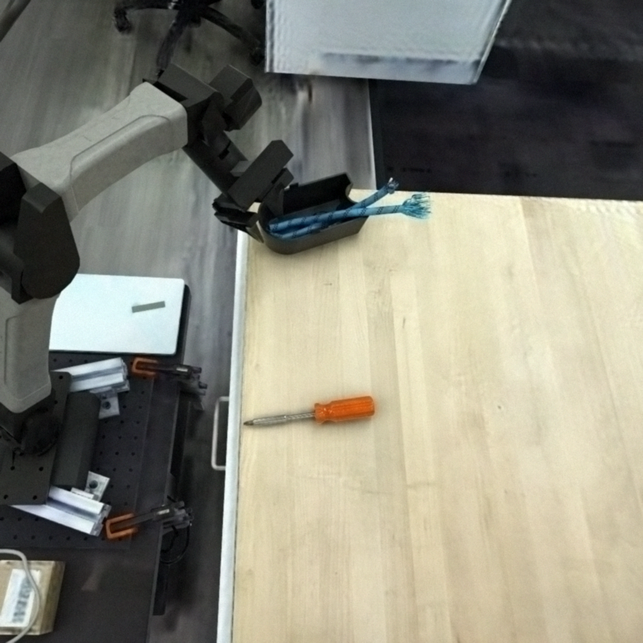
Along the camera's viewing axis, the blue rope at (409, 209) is 89.3 centimeters out.
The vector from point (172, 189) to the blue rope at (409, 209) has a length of 131.2 centimeters.
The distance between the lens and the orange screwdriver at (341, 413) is 78.9 centimeters.
